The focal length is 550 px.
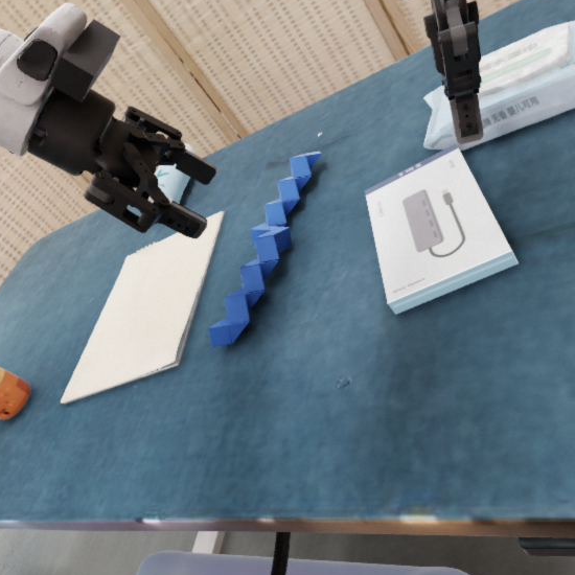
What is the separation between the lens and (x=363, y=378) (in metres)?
0.47

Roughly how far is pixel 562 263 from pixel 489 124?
20.4 centimetres

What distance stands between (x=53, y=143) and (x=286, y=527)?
36.4 cm

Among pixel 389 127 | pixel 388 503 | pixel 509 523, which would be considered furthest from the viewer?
pixel 389 127

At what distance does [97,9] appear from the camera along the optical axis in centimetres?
126.7

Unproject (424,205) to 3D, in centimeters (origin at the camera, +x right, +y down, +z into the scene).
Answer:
(13.8, -8.3, 55.0)

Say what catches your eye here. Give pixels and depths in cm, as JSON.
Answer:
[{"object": "cream notepad", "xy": [119, 347], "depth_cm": 74.3}, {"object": "blue snake puzzle", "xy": [279, 239], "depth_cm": 65.5}]

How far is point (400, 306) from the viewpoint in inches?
19.44

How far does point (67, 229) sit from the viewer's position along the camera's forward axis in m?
1.28

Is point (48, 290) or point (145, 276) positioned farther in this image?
point (48, 290)

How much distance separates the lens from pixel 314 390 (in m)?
0.50

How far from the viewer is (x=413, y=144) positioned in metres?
0.67

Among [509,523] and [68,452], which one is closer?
[509,523]

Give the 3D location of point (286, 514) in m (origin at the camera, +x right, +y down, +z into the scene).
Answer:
(-0.001, 0.176, 0.430)

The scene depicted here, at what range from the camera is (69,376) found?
2.577 feet

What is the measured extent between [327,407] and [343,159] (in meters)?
0.39

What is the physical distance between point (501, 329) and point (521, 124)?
254 millimetres

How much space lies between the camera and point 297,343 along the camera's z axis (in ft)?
1.81
